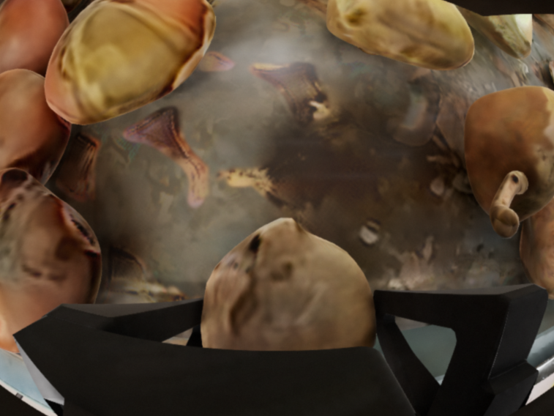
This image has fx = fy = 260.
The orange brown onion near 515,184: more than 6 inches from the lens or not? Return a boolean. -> false
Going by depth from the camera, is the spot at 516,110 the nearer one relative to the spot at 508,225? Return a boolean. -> false
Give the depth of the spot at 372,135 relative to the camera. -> The camera is 6.3 inches from the spot at 372,135.
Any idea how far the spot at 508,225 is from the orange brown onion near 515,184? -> That's roughly 1.5 inches.
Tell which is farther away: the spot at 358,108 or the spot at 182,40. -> The farther one is the spot at 358,108.
